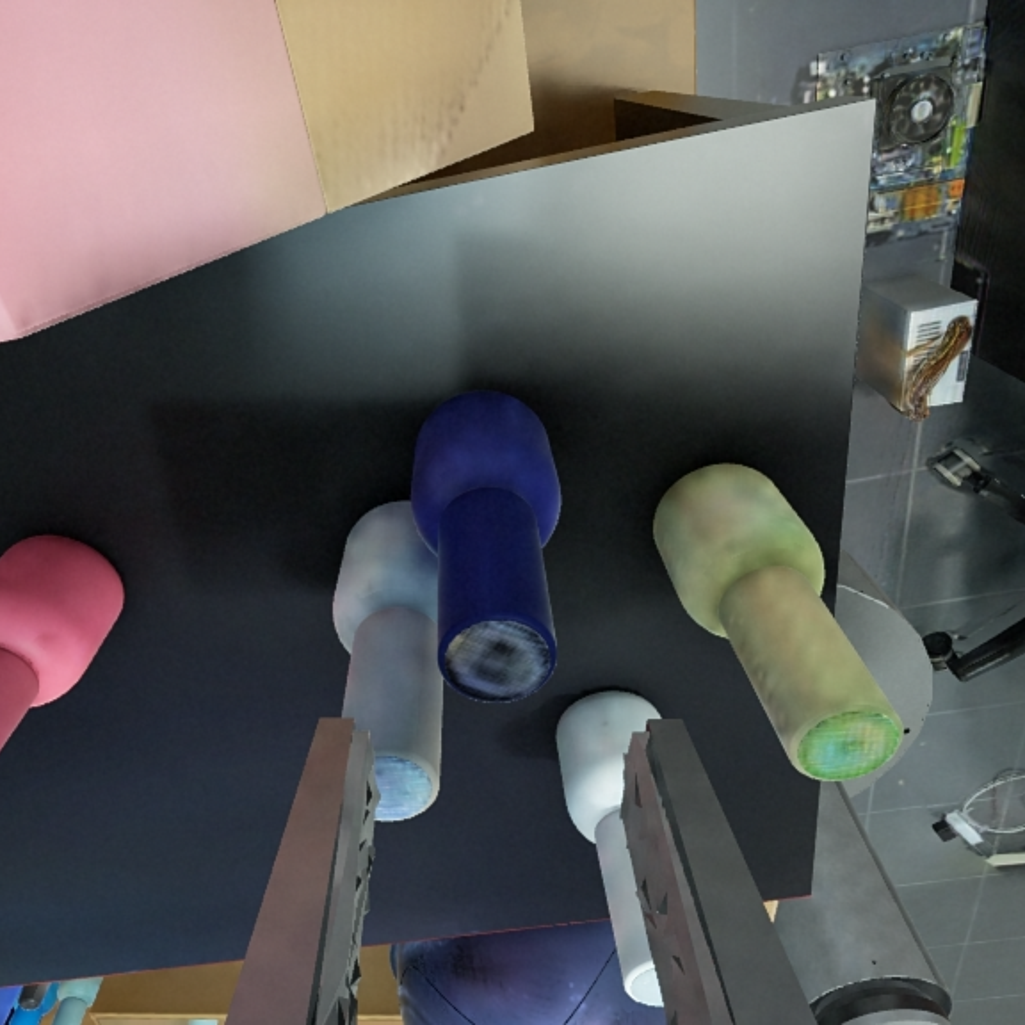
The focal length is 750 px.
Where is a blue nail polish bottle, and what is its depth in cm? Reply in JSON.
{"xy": [516, 463], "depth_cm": 14.6}
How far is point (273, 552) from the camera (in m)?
0.195
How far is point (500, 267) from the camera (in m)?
0.159
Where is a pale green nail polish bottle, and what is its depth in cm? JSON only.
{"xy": [737, 522], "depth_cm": 15.9}
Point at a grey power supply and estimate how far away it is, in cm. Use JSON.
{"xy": [899, 356], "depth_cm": 106.5}
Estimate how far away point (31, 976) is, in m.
0.297
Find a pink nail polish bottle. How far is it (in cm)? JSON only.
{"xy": [20, 602], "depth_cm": 16.8}
